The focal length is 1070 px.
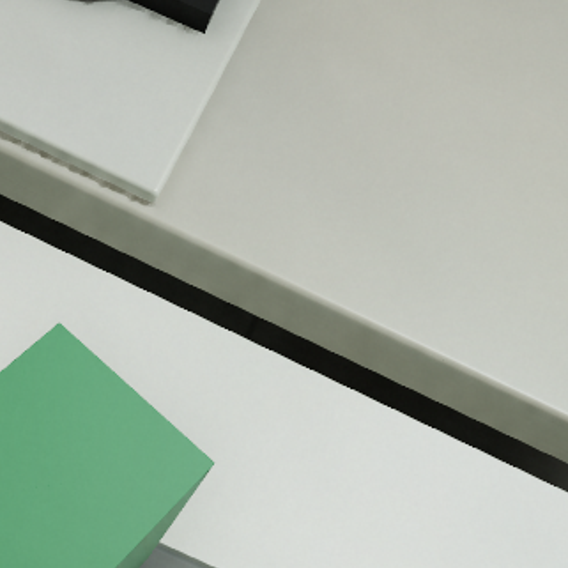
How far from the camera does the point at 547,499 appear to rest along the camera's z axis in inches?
7.71

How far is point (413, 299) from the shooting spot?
0.371m

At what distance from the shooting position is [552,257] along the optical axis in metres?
0.402

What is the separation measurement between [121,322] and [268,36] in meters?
0.251

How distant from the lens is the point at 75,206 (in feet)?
1.177

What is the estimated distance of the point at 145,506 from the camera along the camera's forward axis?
12.5cm

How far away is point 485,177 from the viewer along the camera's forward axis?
0.413 m

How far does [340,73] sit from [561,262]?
0.109 meters

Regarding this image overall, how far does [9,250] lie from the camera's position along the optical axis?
0.613 feet

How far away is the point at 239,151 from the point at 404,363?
0.308 feet

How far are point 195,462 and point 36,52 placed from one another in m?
0.267

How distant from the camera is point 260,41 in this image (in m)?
0.412

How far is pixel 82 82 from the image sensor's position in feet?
1.200

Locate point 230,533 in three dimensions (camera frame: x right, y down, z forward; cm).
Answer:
(-0.9, 4.1, 17.2)

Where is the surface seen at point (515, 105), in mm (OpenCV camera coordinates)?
(92, -71, 440)

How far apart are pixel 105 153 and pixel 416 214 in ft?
0.376

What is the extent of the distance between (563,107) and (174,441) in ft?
1.160

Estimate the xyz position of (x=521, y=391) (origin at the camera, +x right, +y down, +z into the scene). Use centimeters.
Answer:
(8.0, 3.7, 36.5)
